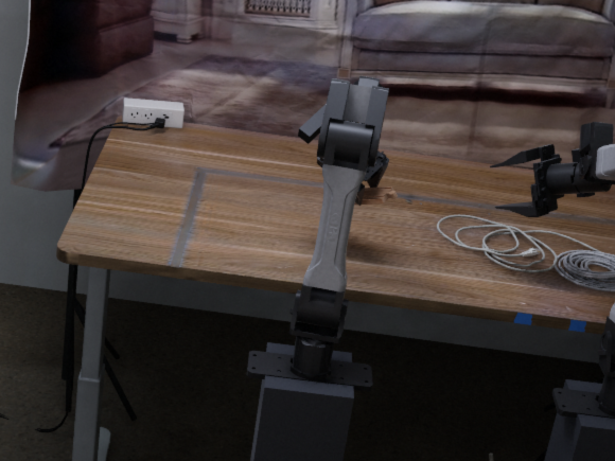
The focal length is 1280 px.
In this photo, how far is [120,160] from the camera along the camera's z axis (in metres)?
2.707

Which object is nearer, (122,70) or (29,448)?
(122,70)

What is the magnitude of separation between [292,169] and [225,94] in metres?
0.264

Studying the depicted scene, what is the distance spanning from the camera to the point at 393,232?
256.7 centimetres

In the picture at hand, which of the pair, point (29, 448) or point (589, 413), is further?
point (29, 448)

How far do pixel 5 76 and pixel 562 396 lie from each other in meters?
2.169

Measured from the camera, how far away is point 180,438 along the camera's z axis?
3.335 metres

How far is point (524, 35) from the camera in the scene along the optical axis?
285.8 cm

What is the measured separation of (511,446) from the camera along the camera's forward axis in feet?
11.541

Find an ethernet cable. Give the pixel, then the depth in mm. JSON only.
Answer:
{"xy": [592, 256], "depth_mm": 2566}

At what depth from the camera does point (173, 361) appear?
3.673 m

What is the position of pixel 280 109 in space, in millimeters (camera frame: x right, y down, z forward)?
(-62, -277, 2940)

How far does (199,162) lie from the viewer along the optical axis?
2758mm

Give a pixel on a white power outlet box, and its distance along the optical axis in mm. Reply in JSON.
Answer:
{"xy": [160, 114], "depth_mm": 2900}

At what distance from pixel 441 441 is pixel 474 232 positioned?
40.99 inches

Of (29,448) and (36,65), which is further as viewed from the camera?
(29,448)

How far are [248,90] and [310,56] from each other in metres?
0.165

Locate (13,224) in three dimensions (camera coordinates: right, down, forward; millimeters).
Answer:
(-888, -19, 3868)

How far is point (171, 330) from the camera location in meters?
3.836
